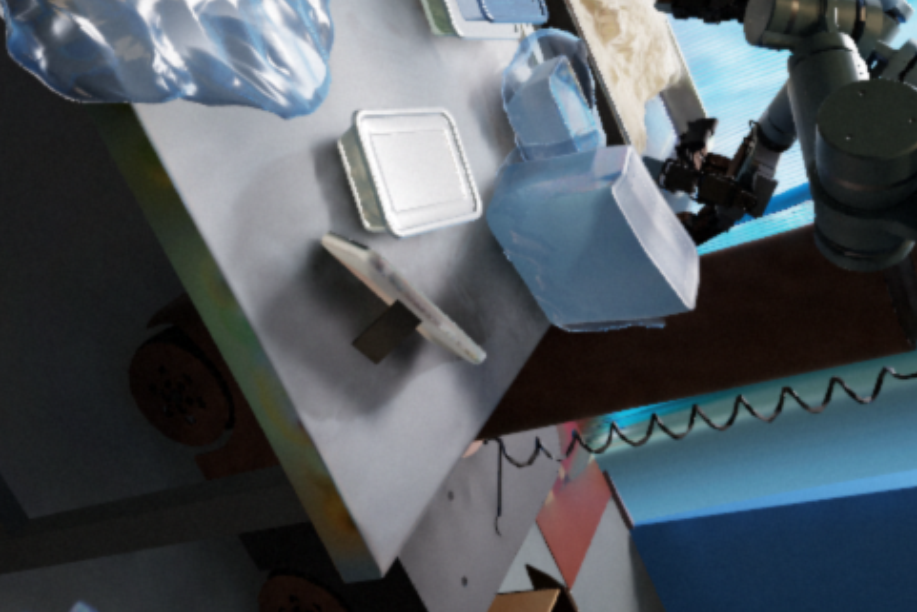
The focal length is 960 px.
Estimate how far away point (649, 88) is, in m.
1.29
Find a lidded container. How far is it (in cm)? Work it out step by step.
Pixel: (353, 174)
Opposite edges: (343, 135), (376, 232)
Apparent size = sqrt((376 - 343)^2 + (232 - 135)^2) = 102 px
Actual size: about 7.8 cm
Distance from the camera = focal length * actual size / apparent size = 960 * 7.8 / 102 = 73.4 cm
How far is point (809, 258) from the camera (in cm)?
98.9
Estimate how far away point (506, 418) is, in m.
1.19
